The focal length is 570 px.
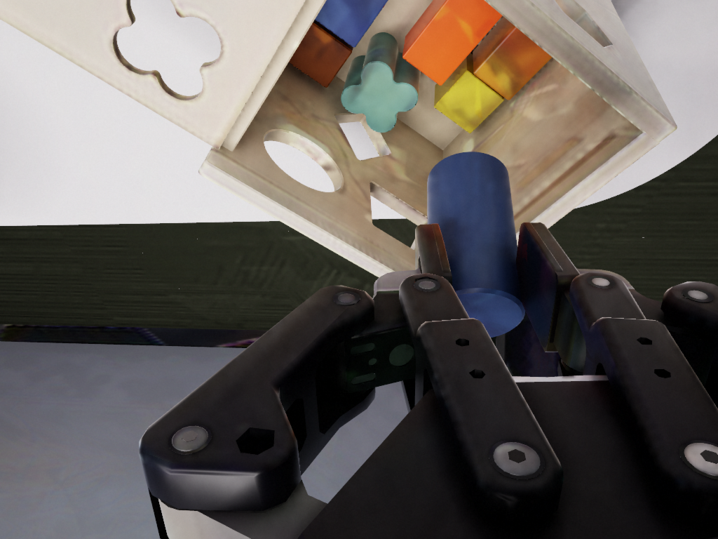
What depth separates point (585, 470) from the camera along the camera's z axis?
0.263 feet

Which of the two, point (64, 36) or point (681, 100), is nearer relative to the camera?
point (64, 36)

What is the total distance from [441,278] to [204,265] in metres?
1.54

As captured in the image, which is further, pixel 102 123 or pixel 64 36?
pixel 102 123

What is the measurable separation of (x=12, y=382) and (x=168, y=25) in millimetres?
1748

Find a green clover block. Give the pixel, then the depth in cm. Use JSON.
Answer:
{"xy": [370, 81], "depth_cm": 31.5}

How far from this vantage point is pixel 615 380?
3.66 inches

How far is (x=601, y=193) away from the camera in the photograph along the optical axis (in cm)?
40.2

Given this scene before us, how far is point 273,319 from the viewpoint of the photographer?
173.0 cm

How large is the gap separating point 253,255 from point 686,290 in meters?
1.47

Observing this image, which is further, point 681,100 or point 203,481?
point 681,100

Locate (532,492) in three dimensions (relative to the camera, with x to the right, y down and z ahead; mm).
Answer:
(21, 27, 69)

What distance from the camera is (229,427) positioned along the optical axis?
87mm

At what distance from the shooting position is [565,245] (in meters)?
1.39

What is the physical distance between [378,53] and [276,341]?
247 mm

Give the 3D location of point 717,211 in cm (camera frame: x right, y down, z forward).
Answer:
(80.6, -13.0, 127.2)

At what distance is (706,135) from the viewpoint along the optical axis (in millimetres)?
362

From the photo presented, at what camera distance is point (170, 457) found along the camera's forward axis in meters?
0.08
